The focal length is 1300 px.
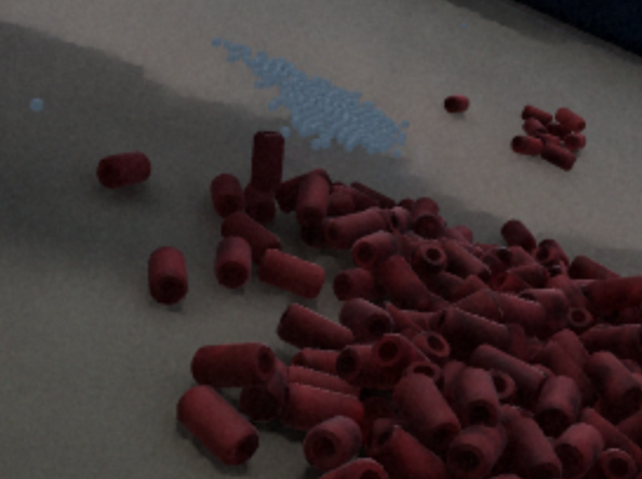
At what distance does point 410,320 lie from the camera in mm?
200

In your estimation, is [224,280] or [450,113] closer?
[224,280]

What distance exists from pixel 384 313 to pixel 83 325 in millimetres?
43

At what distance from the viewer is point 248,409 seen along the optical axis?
0.17 metres

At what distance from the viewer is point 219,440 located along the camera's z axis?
6.02 inches

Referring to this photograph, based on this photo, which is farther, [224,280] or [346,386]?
[224,280]

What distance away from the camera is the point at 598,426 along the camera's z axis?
0.581ft

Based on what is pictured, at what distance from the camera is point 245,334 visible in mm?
192

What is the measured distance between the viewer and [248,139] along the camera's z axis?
11.35 inches

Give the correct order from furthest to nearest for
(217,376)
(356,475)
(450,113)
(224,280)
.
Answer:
(450,113), (224,280), (217,376), (356,475)

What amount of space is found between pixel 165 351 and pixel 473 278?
62 millimetres

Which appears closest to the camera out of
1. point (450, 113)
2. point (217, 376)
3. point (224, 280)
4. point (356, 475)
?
point (356, 475)

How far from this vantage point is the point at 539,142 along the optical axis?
0.40 m

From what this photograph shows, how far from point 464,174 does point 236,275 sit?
146 millimetres

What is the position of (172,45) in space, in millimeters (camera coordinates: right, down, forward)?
(-38, -50, 341)

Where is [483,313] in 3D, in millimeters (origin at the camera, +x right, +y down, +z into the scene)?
(24, 11, 192)

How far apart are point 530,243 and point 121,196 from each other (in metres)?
0.10

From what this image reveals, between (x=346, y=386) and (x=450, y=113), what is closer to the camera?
(x=346, y=386)

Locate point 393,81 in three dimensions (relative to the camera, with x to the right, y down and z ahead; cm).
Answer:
(2.4, -5.1, 42.2)

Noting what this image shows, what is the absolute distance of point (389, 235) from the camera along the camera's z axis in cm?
22.7

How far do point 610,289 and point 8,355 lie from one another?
11.4cm

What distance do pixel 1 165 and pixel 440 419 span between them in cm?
9.4

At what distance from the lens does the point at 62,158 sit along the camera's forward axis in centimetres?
22.9
